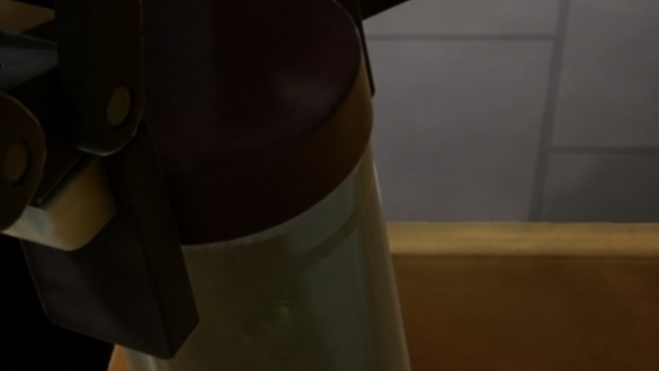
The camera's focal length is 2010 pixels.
| the surface at (86, 356) camera range | 668 millimetres |
| camera depth of the surface at (23, 80) | 226 millimetres |
| measured depth of the surface at (542, 148) | 1624 millimetres |
| the surface at (47, 319) → the surface at (446, 249) length | 215 millimetres |
| the surface at (521, 78) → the surface at (112, 221) length | 1459 millimetres |
| depth reading for the surface at (446, 249) | 474 millimetres |
| the surface at (521, 78) depth estimate | 1694 millimetres |
